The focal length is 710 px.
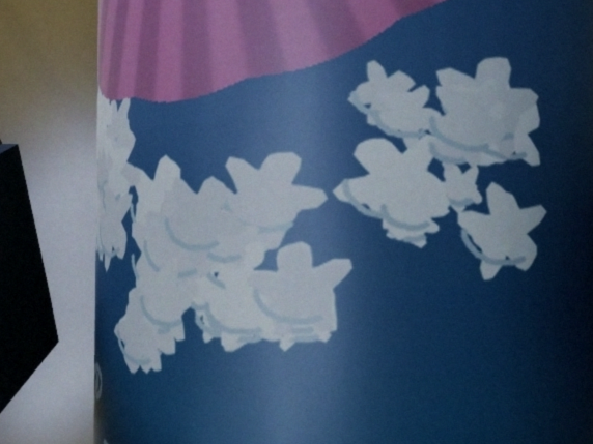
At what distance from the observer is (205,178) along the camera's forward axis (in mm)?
66

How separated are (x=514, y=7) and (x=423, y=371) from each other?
0.034m

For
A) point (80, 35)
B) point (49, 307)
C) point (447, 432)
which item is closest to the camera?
point (447, 432)

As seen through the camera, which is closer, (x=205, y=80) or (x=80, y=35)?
(x=205, y=80)

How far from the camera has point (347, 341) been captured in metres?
0.061

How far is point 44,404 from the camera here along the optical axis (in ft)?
0.431

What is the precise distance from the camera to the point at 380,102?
62 millimetres

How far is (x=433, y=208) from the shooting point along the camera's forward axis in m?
0.062

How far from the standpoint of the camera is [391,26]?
0.205 ft

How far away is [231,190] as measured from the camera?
2.55 inches

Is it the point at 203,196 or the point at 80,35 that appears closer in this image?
the point at 203,196

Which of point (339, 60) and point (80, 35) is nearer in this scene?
point (339, 60)

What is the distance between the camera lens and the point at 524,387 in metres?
0.063

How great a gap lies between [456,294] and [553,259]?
0.037ft

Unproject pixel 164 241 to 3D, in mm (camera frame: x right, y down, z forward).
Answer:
(-12, 2, 69)

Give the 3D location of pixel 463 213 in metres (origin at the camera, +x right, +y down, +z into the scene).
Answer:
(0.015, -0.001, 0.062)

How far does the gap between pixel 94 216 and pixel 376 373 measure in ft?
0.278

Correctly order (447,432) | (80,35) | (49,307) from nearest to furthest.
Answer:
(447,432) → (49,307) → (80,35)

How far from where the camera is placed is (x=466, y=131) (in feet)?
0.205

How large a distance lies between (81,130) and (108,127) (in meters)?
0.059

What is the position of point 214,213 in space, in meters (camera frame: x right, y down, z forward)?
(-0.007, -0.001, 0.066)
